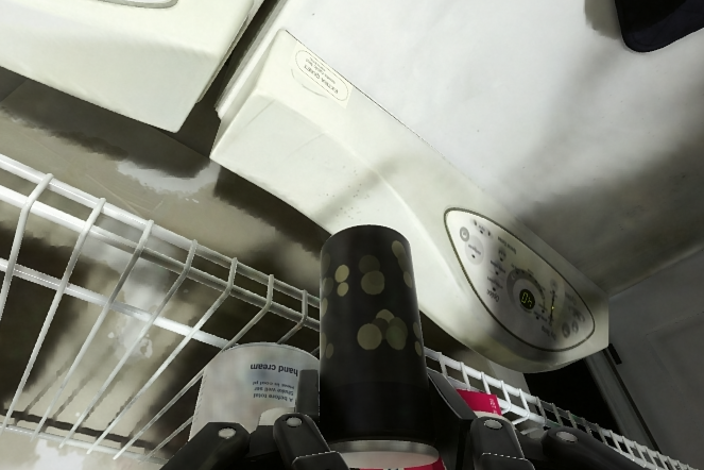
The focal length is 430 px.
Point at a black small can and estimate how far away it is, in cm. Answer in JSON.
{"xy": [358, 390], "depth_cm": 14.2}
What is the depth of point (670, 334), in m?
1.567
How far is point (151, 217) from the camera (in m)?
0.670
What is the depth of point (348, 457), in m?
0.143
